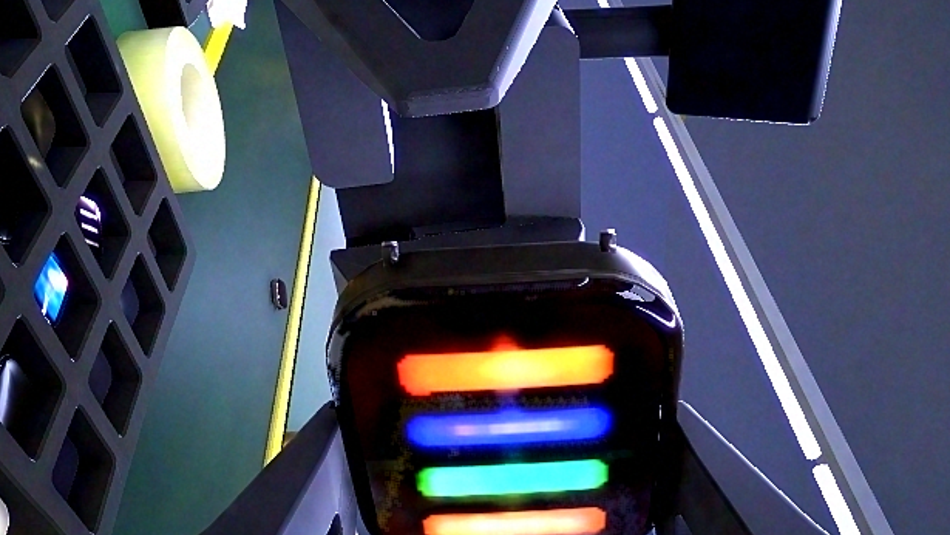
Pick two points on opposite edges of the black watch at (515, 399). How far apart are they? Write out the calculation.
Real size ≈ 4.0 cm
Opposite edges: (333, 409), (679, 390)
Size in pixels = √((679 - 333)² + (409 - 390)²) = 347 px
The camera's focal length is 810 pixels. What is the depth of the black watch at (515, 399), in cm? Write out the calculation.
Depth = focal length × real size / size in pixels = 810 × 4.0 / 347 = 9.3 cm
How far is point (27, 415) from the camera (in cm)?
47.0
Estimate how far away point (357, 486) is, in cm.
10.2
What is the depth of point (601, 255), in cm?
8.8
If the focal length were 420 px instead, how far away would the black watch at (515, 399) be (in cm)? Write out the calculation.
Depth = focal length × real size / size in pixels = 420 × 4.0 / 347 = 4.8 cm
